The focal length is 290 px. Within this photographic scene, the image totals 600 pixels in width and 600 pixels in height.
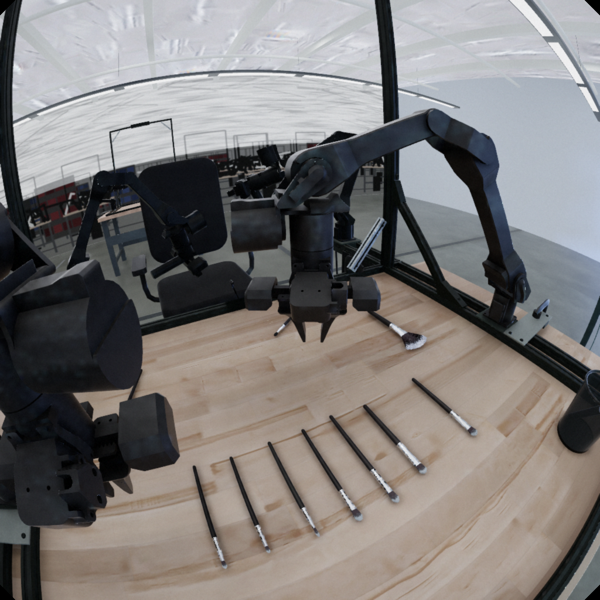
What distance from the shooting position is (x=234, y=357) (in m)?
0.503

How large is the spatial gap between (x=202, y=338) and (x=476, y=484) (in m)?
0.536

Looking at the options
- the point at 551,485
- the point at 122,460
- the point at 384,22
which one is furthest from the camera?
the point at 384,22

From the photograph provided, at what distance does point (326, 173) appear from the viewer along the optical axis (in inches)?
11.48

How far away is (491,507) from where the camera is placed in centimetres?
21.7

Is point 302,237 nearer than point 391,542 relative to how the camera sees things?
No

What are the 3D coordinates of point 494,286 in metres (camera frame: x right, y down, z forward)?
(0.405, -0.029, 0.499)

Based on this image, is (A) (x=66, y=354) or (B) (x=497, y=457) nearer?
(A) (x=66, y=354)

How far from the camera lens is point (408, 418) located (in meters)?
0.361

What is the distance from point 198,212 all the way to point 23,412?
2.839 ft

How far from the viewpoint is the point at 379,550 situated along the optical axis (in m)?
0.205

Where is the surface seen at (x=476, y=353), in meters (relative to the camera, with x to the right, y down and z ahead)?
(0.335, 0.102, 0.463)

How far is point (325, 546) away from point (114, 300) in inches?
11.68

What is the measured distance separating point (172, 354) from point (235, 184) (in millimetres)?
567

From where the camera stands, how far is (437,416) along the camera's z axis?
1.167 feet

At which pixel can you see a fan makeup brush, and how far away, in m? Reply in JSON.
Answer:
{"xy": [413, 343], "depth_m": 0.498}

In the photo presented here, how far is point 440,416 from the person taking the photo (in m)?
0.355

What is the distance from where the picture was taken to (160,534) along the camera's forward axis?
217 millimetres

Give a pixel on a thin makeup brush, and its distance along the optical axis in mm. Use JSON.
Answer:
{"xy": [255, 521], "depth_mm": 240}
